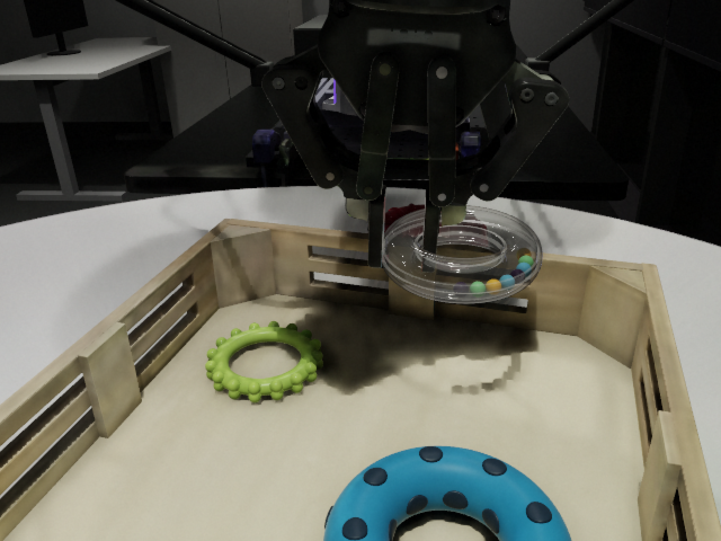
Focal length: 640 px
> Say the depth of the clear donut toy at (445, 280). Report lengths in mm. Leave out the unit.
295
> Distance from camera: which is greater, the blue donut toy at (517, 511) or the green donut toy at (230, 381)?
green donut toy
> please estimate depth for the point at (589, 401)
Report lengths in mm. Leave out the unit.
344
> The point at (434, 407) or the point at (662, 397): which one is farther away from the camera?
point at (434, 407)
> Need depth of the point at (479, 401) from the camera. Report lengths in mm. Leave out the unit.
346
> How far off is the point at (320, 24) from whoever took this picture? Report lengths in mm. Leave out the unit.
1506
